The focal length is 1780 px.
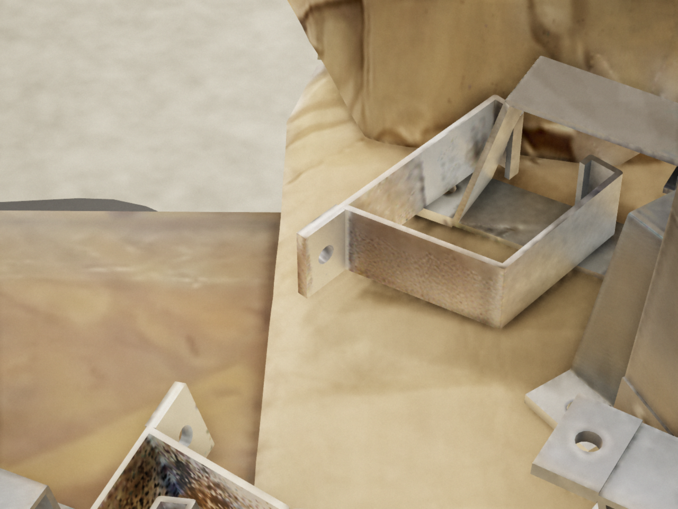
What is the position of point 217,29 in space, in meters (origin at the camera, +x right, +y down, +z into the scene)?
(-0.130, -0.240, 1.909)

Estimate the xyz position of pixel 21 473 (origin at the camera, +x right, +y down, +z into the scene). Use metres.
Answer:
(-0.066, 0.046, 0.373)

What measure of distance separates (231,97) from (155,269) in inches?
55.44

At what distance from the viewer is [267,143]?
176.3cm

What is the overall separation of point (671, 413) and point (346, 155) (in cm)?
14.1

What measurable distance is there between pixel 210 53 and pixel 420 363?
5.007 ft

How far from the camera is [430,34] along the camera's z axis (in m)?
0.424

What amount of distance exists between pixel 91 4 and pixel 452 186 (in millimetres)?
1575

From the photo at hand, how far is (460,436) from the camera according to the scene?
359 mm

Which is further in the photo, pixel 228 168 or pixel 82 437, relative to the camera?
pixel 228 168

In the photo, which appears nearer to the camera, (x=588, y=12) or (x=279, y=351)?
(x=279, y=351)

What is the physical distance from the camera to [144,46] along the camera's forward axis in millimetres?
1881

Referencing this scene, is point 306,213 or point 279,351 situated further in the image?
point 306,213

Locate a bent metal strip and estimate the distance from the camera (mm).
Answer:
[648,125], 373 mm

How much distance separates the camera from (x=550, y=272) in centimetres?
38.6

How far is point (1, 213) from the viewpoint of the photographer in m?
0.435

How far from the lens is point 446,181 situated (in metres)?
0.409

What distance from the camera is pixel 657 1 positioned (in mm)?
412
